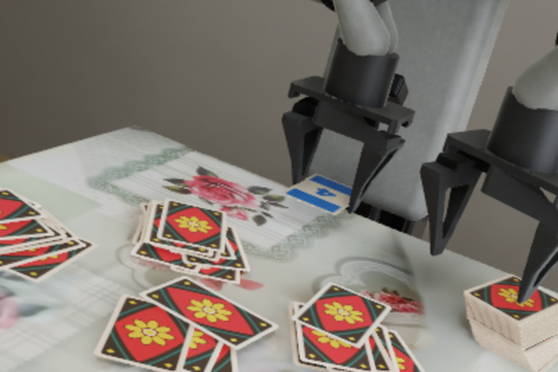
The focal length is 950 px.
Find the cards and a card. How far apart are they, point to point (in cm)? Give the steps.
Cards: at (170, 351), depth ~ 59.7 cm
Card: at (318, 189), depth ~ 87.2 cm
Gap in the image plane ~ 14.5 cm
Depth gap = 87.2 - 59.7 = 27.5 cm
Total distance = sqrt(gap in the image plane**2 + depth gap**2) = sqrt(14.5**2 + 27.5**2) = 31.1 cm
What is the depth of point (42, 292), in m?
0.634
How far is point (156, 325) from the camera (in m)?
0.623
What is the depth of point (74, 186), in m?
0.814
